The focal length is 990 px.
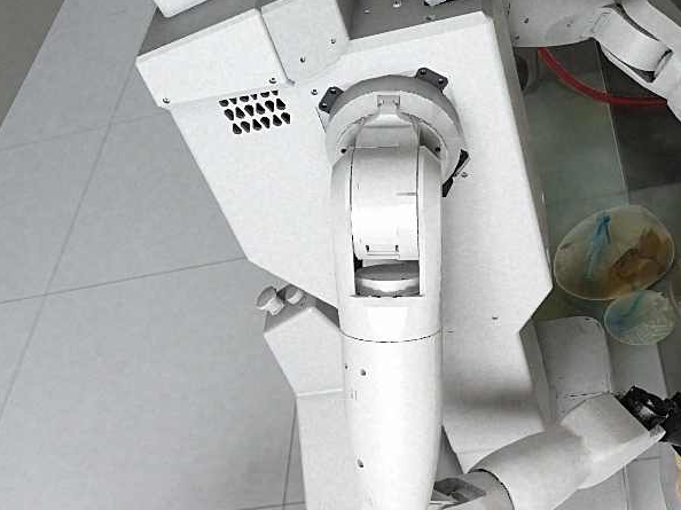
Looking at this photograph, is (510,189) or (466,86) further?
(510,189)

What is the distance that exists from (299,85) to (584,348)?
0.881 m

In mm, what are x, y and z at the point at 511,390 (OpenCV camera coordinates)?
(257, 202, 1455)

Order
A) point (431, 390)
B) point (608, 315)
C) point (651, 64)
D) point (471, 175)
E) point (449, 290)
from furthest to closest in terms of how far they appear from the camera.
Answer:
point (608, 315)
point (651, 64)
point (449, 290)
point (471, 175)
point (431, 390)

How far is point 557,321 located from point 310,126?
0.848 m

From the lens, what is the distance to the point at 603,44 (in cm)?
154.5

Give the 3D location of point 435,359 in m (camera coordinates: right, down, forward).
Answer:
(0.103, 0.114, 1.068)

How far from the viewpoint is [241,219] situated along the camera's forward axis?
1.265 metres

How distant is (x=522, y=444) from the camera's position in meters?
1.282

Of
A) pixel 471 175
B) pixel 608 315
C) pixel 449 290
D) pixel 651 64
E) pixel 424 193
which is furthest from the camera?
pixel 608 315

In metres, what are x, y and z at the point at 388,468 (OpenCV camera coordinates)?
(0.053, 0.236, 1.079)

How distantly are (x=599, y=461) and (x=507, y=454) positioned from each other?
5.63 inches

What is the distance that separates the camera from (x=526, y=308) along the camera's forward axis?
4.373 feet

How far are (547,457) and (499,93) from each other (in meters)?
0.481

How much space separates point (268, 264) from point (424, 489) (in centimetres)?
38.2

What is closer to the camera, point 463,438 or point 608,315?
point 463,438

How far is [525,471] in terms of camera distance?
1.235m

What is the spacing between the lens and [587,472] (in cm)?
130.3

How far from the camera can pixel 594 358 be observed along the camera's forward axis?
173.9 cm

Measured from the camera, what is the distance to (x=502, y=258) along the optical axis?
1.273m

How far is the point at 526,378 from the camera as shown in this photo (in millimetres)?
1436

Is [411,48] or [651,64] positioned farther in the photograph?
[651,64]

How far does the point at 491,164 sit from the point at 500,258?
6.07 inches
